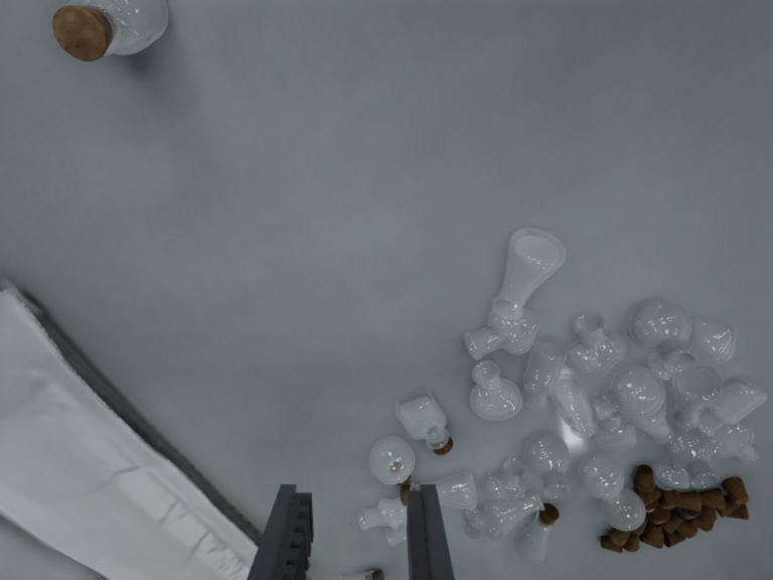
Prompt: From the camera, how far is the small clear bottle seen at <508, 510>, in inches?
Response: About 9 in

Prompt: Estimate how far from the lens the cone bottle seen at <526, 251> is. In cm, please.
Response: About 14 cm

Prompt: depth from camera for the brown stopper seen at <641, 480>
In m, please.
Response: About 0.23 m

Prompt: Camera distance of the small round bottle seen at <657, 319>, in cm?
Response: About 16 cm

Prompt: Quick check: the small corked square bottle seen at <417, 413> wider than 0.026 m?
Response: No

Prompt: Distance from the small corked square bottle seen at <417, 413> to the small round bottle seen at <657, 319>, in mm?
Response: About 87 mm

